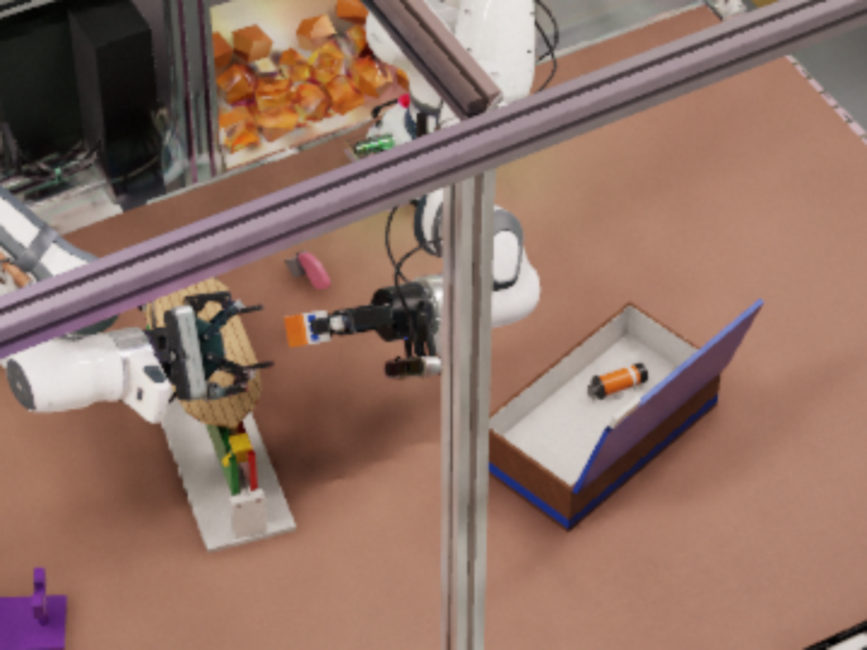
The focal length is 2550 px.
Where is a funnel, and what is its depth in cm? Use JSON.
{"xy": [603, 388], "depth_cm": 370.1}
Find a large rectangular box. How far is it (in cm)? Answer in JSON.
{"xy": [564, 463], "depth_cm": 364.5}
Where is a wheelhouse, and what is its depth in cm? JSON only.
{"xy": [302, 331], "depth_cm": 339.8}
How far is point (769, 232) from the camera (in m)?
4.002
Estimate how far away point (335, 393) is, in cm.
379.5
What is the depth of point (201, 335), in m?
3.335
